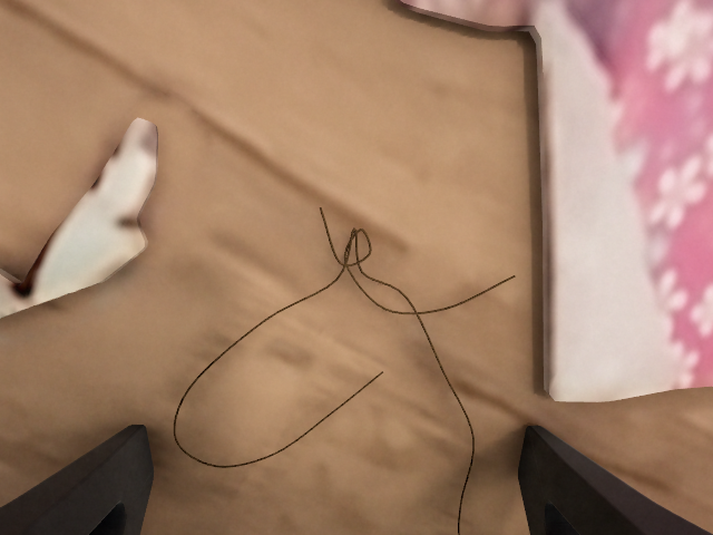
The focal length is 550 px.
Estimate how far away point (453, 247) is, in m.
0.10
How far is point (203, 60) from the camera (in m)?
0.08
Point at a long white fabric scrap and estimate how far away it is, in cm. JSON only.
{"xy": [105, 249], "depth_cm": 9.1}
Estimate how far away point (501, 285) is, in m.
0.10
